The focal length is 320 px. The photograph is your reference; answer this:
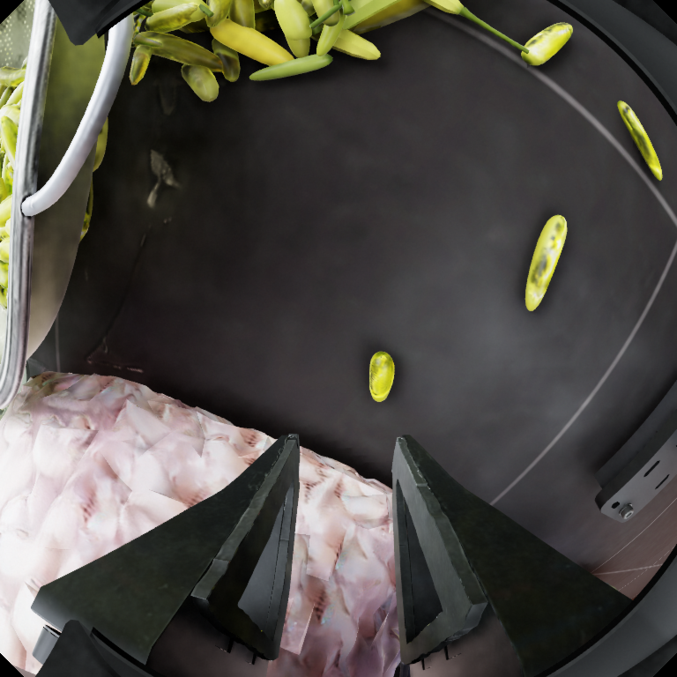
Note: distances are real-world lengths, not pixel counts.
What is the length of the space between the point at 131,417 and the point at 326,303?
0.106m

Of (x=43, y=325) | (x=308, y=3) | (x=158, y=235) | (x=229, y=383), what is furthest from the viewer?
(x=229, y=383)

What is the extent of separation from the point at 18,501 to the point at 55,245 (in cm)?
10.7

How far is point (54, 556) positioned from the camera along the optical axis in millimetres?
62

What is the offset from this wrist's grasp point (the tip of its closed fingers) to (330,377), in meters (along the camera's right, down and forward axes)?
(-0.007, -0.016, 0.061)

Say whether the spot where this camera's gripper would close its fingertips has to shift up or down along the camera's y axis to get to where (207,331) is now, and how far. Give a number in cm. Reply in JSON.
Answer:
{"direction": "up", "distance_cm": 3.8}

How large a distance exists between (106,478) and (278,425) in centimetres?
9.6

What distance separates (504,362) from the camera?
0.146 meters

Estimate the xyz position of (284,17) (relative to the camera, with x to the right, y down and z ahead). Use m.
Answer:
(-0.020, -0.117, 0.072)

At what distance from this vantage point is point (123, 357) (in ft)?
0.533

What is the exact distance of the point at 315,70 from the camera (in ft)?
0.326

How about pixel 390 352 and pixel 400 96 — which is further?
pixel 390 352

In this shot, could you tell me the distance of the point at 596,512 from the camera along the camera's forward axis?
200mm

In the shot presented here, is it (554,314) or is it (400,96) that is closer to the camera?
(400,96)

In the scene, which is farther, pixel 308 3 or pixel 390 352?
pixel 390 352

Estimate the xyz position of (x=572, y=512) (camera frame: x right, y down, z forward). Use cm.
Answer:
(20.7, 15.4, 19.8)

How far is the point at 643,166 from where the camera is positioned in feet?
0.310

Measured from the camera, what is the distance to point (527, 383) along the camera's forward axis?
15.0cm

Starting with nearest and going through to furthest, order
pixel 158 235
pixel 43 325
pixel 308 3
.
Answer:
pixel 308 3 → pixel 43 325 → pixel 158 235

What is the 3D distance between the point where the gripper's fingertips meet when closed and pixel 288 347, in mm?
69

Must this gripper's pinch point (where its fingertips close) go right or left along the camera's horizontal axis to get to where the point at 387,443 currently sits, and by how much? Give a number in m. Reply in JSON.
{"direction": "right", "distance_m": 0.025}

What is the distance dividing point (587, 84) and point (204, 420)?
25.4cm

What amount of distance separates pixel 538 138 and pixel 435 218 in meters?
0.065

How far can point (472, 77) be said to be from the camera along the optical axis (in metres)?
0.094

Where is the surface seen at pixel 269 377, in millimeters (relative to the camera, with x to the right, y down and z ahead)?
(-35, 20, 159)

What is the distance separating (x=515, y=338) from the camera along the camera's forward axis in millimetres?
140

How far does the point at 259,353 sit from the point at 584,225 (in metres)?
0.174
